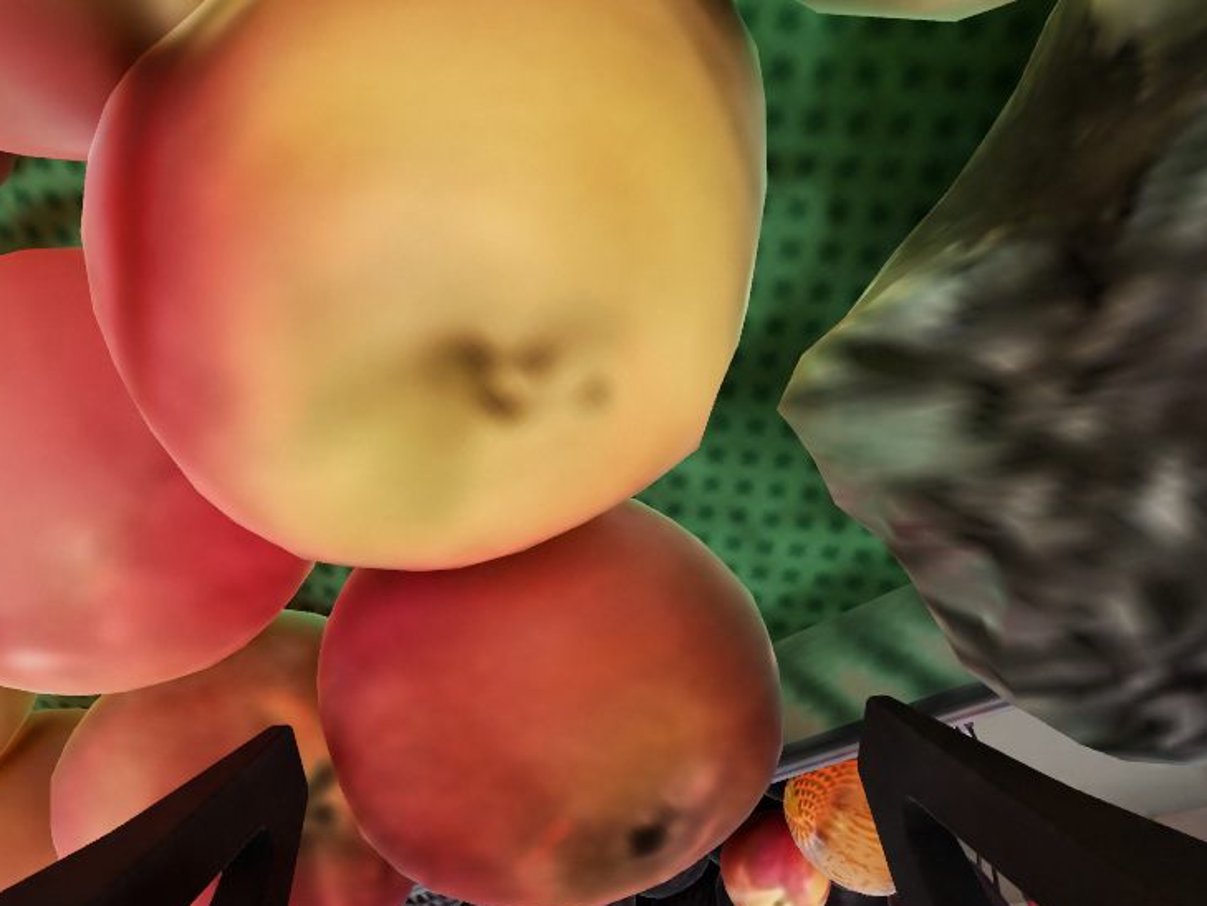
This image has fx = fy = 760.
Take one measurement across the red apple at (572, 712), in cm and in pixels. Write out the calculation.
Actual size ≈ 6.6 cm
Opposite edges: (336, 771), (776, 662)
Size in the image = √((776 − 336)² + (771 − 662)²) = 453 px
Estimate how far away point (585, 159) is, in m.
0.066
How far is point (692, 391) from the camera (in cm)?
8.0
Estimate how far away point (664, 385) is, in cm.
7.7
